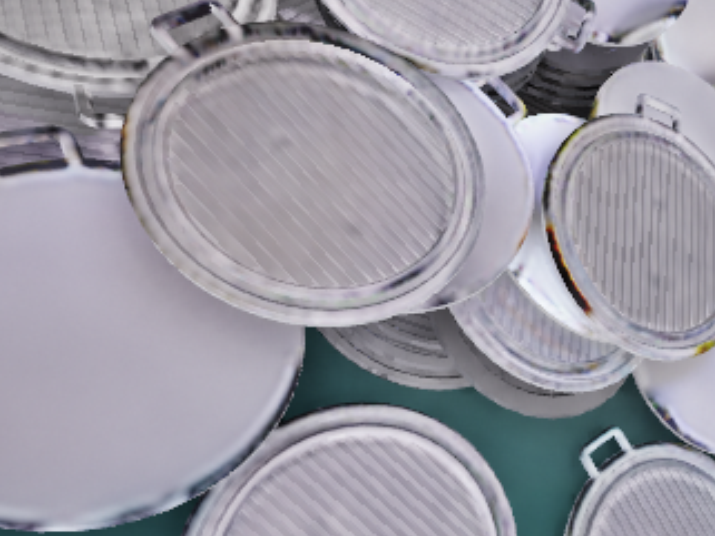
Question: In this picture, how far from the camera is the surface at <12, 417>?
Answer: About 6.4cm

Question: The surface at <266, 517> — depth?
Answer: About 6.5cm

Question: Quick one: depth of the surface at <562, 147>?
Answer: About 7.8cm

Question: In the actual world, the surface at <212, 143> is how far from the surface at <270, 32>?
Answer: About 1.8cm

Question: i need the depth for the surface at <270, 32>
Answer: About 7.9cm

Question: Please tell me the depth of the surface at <698, 499> as seen from the camera.
Answer: About 7.1cm

